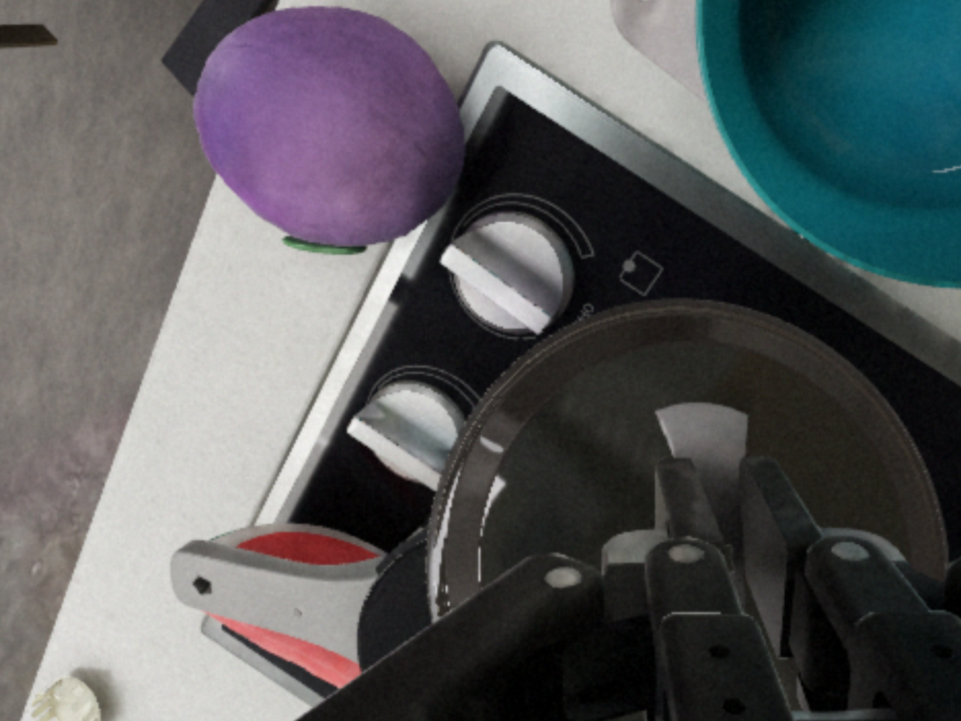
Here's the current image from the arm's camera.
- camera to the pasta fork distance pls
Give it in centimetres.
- 45.1cm
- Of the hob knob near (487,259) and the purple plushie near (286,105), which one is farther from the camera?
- The hob knob
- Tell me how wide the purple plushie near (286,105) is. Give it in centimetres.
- 7.2cm
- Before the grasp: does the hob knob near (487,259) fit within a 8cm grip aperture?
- Yes
